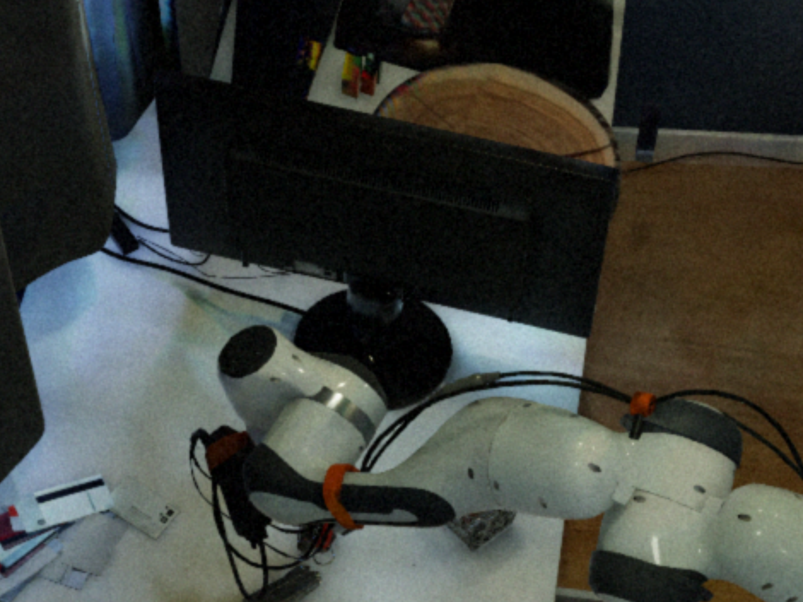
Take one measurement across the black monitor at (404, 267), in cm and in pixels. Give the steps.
True size: about 56.1 cm
Opposite edges: (167, 216), (596, 309)
Size in the image = sqrt((596 - 167)^2 + (309 - 216)^2) = 439 px
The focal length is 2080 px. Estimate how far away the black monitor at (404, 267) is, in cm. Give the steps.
Depth = focal length * true size / size in the image = 2080 * 56.1 / 439 = 265.8 cm
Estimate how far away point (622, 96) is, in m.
3.86
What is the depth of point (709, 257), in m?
3.85
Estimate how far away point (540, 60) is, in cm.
311.5
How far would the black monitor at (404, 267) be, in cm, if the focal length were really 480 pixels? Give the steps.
Depth = focal length * true size / size in the image = 480 * 56.1 / 439 = 61.3 cm
